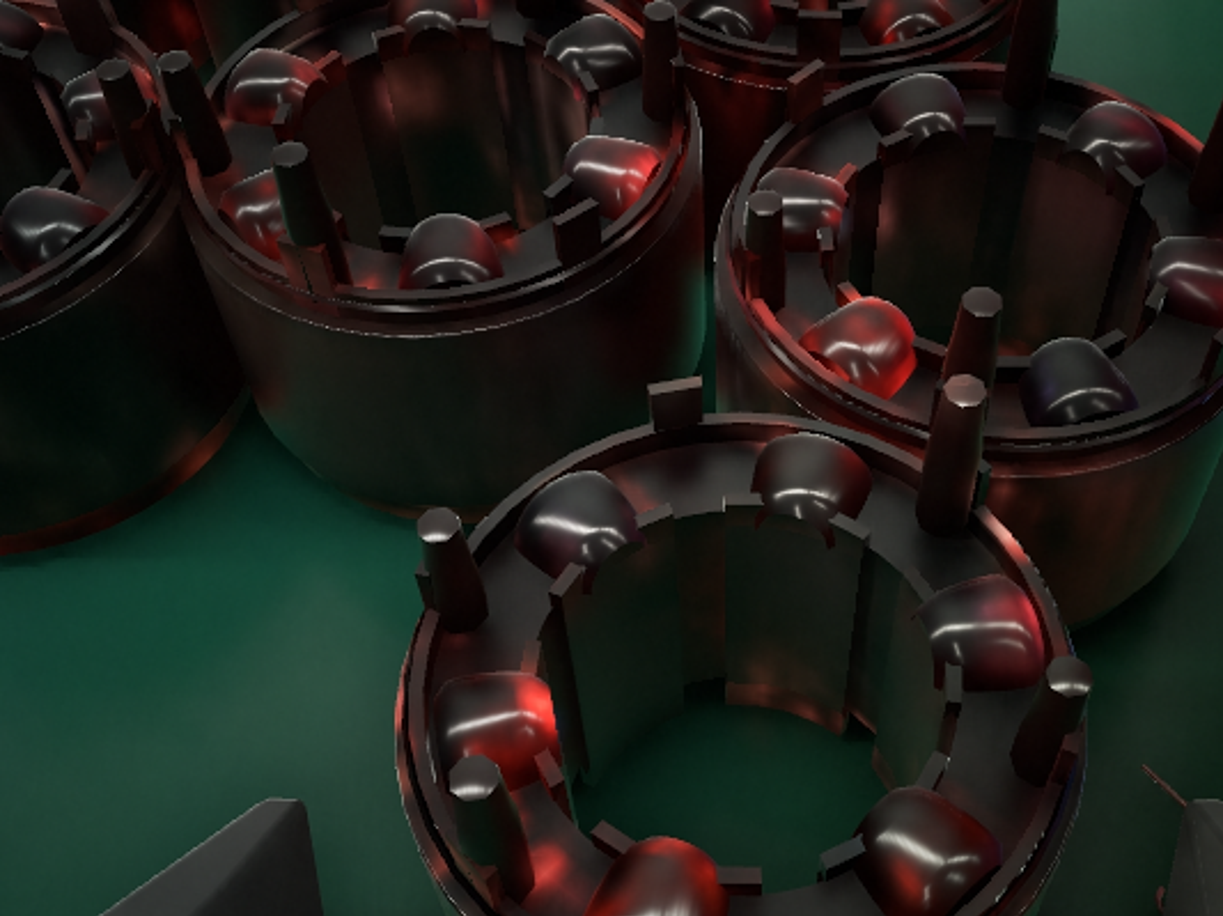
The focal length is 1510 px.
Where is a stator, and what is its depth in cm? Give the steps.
Position in the image: (834, 565)
Opposite edges: (408, 646), (1071, 646)
Size in the image = 1071 − 408 = 663 px
Actual size ≈ 4.7 cm
Distance = focal length × actual size / size in the image = 1510 × 4.7 / 663 = 10.7 cm
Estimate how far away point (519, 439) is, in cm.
14.1
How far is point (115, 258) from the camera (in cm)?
13.4
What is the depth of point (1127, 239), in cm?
14.1
